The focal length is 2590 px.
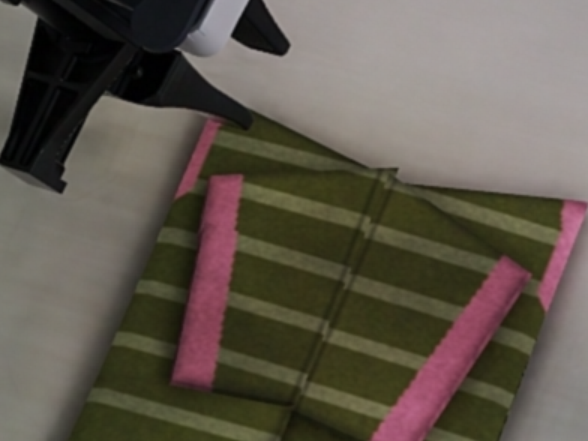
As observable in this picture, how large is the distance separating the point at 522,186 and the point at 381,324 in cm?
9.8

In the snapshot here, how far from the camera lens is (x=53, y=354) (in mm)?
1031

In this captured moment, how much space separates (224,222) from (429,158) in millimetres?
95

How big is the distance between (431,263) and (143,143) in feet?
0.454

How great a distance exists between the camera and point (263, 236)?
1045 mm

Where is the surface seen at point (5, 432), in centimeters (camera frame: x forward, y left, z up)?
(101.1, 11.3, -8.3)

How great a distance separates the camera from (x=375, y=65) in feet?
3.644

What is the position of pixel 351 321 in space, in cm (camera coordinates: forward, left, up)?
(102.2, -2.3, -4.0)

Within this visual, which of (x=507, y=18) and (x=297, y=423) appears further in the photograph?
(x=507, y=18)

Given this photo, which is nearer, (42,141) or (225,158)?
(42,141)

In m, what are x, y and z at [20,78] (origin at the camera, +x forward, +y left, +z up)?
(1.109, 0.117, 0.061)

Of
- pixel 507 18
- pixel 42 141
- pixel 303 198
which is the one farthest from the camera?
pixel 507 18

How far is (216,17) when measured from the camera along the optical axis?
0.900 metres

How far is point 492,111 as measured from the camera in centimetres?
109.6

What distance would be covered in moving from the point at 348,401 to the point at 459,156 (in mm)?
136

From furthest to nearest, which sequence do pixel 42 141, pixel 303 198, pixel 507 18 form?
pixel 507 18 > pixel 303 198 > pixel 42 141

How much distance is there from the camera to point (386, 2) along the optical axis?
1.130 metres

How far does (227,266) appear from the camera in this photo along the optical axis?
1.037 m

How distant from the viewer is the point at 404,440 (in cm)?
99.1

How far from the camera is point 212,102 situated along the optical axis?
100.8cm

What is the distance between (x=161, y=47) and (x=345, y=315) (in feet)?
0.580

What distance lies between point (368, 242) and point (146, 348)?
100 mm

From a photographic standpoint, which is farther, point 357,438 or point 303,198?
point 303,198
